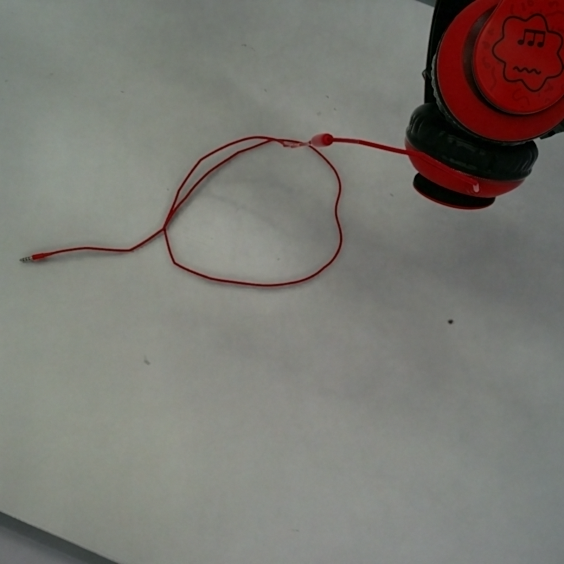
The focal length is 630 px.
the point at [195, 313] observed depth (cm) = 63
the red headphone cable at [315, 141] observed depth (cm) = 42
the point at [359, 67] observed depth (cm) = 75
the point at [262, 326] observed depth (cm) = 64
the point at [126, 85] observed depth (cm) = 71
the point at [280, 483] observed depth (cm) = 59
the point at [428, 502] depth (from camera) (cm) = 60
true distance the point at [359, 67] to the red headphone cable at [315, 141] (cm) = 37
